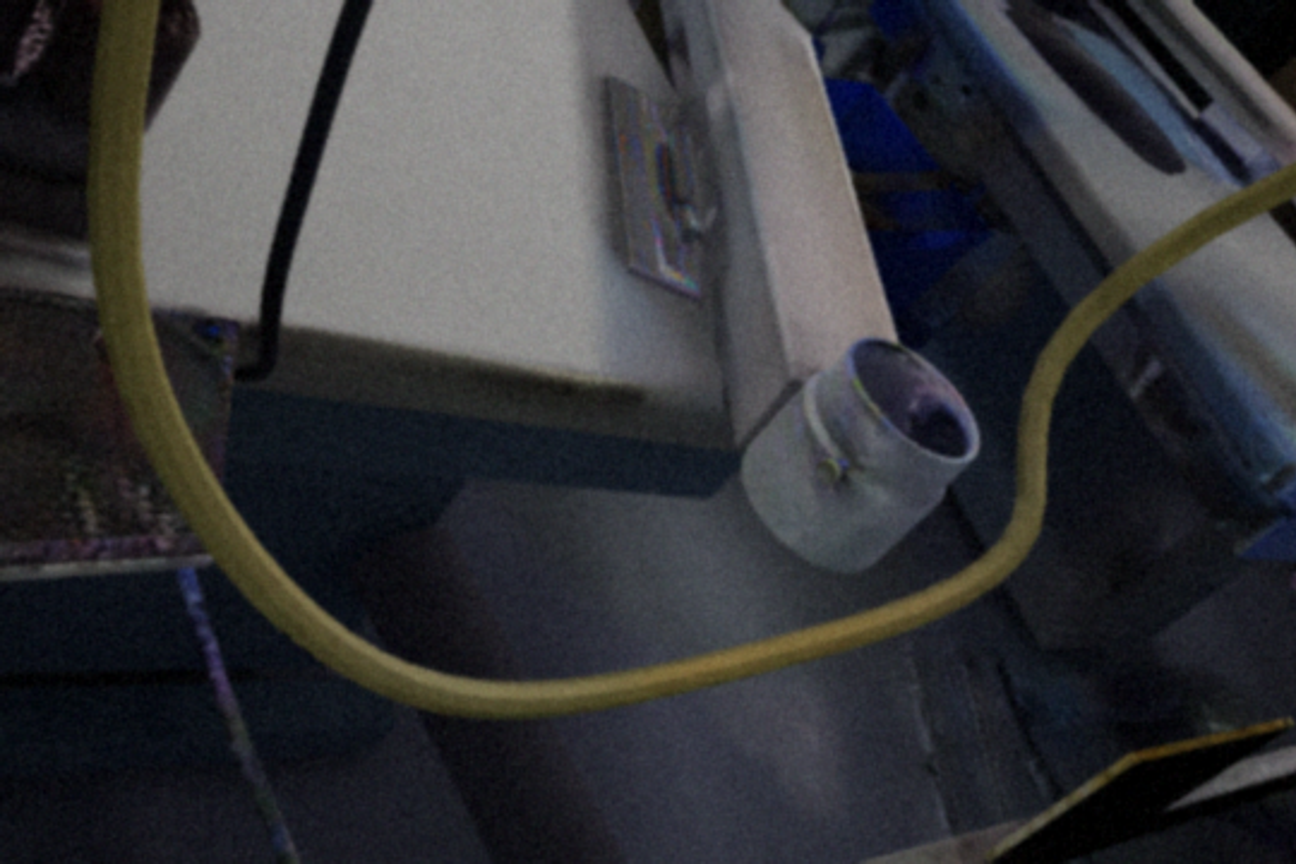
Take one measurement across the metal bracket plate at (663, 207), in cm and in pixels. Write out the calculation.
Actual size ≈ 6.1 cm
Edge pixels: (619, 192), (695, 183)
Size in pixels = sqrt((695 - 619)^2 + (192 - 183)^2) = 77 px
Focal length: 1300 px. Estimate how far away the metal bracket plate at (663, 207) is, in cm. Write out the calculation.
Distance = focal length * actual size / size in pixels = 1300 * 6.1 / 77 = 103.0 cm
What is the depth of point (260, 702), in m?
1.311
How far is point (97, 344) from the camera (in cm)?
59.1
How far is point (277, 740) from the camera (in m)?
1.315
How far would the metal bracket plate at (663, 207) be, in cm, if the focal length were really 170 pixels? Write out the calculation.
Distance = focal length * actual size / size in pixels = 170 * 6.1 / 77 = 13.5 cm
